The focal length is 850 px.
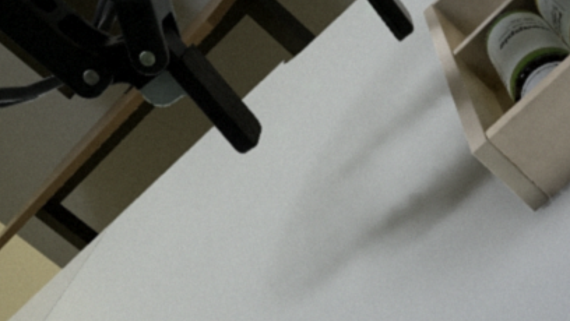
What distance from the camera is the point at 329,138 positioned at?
0.493 meters

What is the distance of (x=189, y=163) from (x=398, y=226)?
22.33 inches

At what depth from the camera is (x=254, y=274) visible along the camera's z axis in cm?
42.5

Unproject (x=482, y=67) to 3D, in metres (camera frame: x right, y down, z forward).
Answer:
(0.074, -0.035, 0.315)

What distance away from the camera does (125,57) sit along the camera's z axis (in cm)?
27.4

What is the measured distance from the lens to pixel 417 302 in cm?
26.6

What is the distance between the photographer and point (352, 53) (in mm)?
606

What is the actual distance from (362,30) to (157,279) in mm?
237

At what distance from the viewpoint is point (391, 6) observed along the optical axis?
0.850ft

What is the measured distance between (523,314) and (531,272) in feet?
0.048

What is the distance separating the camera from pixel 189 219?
661 millimetres

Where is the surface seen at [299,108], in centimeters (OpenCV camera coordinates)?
(1.1, -3.8, 62.2)

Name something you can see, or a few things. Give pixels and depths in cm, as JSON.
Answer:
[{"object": "white bottle", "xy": [513, 49], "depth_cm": 26.7}]

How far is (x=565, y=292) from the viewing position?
20.6 cm

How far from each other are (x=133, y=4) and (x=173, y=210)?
496 millimetres
